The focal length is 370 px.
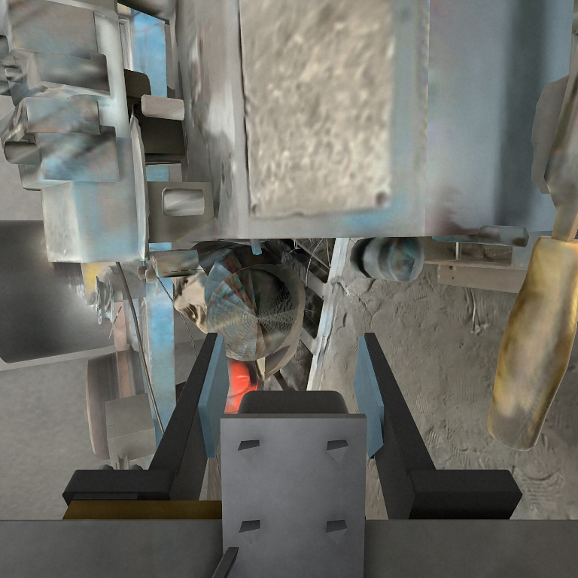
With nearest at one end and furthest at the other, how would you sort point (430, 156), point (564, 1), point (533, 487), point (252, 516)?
point (252, 516), point (430, 156), point (564, 1), point (533, 487)

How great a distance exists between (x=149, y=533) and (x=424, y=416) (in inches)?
54.36

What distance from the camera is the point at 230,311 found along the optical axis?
0.296 meters

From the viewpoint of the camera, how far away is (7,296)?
1328 millimetres

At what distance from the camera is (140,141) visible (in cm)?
25.2

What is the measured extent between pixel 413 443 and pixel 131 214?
0.250 metres

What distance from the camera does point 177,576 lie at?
2.92 inches

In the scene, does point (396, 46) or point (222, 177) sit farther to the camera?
point (222, 177)

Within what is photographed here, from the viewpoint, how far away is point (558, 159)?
0.157m

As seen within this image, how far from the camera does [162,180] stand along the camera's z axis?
3.610 ft

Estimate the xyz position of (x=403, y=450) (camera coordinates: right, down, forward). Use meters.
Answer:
(0.033, 0.047, 0.106)

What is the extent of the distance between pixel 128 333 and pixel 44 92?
148.9 cm

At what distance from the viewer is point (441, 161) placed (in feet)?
0.559

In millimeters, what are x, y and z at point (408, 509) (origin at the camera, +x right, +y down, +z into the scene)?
(32, 60, 99)

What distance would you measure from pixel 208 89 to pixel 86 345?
1.579 meters

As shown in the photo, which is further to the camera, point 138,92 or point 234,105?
point 138,92

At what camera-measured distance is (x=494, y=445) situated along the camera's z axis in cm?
106.4
